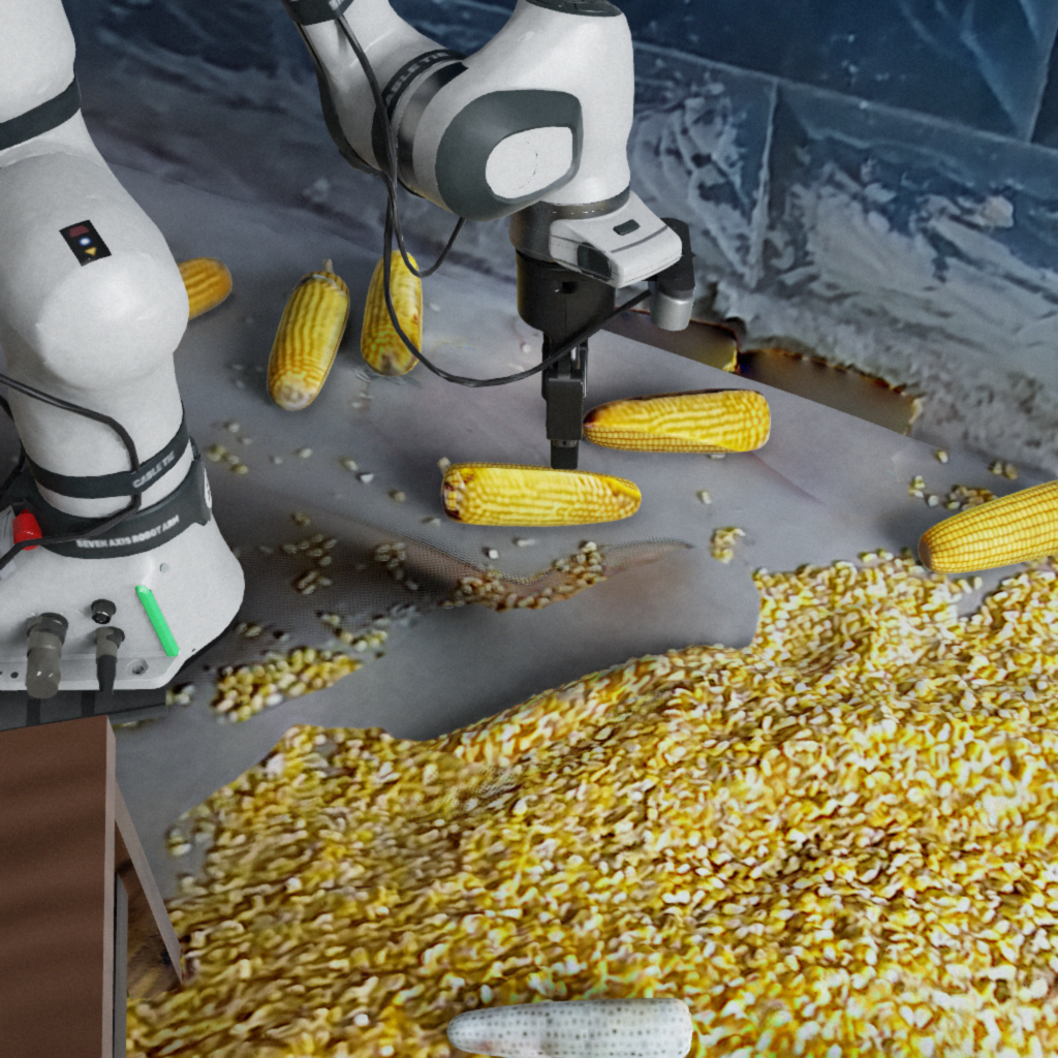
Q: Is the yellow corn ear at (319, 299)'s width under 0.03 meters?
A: No.
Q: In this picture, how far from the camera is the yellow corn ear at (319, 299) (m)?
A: Somewhere near 1.39 meters.
